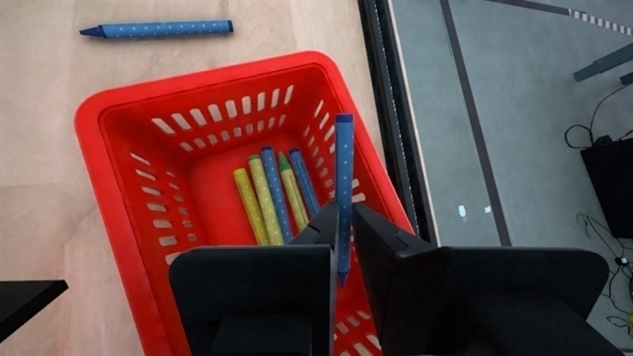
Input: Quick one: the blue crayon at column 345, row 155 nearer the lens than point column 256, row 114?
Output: yep
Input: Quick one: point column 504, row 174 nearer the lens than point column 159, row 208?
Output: nope
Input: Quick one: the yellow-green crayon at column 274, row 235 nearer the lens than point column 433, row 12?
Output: yep
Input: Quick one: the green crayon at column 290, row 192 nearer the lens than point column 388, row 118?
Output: yep
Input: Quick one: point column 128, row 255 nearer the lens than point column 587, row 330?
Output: nope
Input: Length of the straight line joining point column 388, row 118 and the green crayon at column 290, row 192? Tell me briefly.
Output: Roughly 0.093 m in a straight line.
